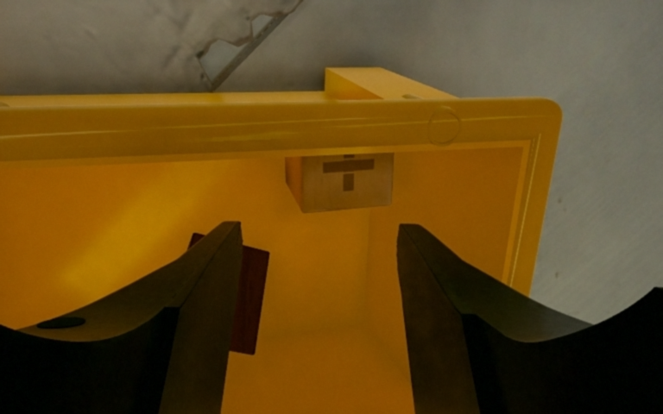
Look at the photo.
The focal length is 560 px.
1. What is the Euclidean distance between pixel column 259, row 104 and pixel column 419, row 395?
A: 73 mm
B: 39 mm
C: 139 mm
A
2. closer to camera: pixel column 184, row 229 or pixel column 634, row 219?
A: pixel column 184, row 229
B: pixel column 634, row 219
A
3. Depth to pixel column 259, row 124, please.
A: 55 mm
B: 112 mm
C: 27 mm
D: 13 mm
B
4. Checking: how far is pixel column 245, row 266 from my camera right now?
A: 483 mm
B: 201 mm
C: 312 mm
B
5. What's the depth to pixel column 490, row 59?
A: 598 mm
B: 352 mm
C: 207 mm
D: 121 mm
C
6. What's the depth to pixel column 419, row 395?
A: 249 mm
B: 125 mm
B
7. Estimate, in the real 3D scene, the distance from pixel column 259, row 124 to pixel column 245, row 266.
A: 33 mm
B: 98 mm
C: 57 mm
B
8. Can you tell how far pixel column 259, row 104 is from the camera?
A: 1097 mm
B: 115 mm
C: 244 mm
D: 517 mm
B
